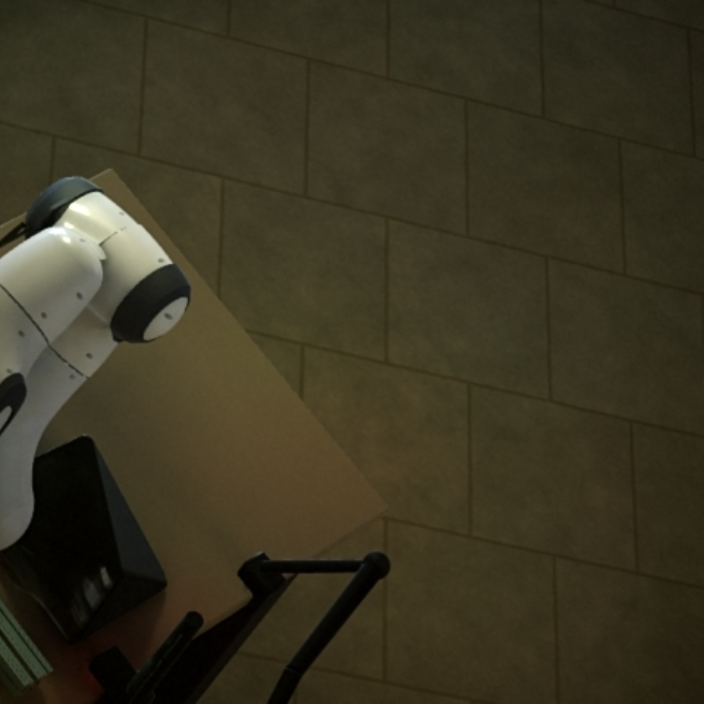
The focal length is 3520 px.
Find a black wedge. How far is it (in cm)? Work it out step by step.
Position in the image: (53, 558)
Endpoints: (16, 572), (130, 510)
Span in the image = √((130 − 16)² + (572 − 510)²) = 130 px
Actual span ≈ 16.8 cm
Distance = focal length × actual span / span in the image = 3520 × 16.8 / 130 = 454.9 cm
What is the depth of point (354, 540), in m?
5.75
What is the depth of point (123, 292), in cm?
400.5
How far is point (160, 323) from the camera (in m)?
4.02
